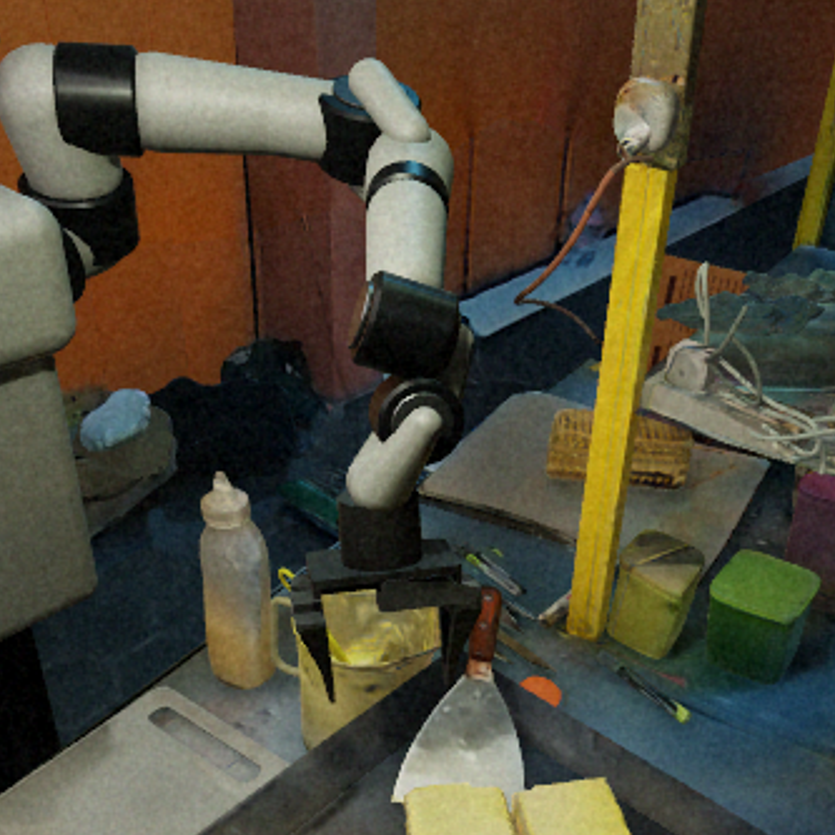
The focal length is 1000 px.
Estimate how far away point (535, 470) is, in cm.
138.2
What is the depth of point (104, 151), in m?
0.829
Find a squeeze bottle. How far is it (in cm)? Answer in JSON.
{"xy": [239, 590], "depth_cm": 94.6}
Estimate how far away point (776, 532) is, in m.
1.297
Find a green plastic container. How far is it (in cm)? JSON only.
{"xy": [750, 635], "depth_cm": 102.6}
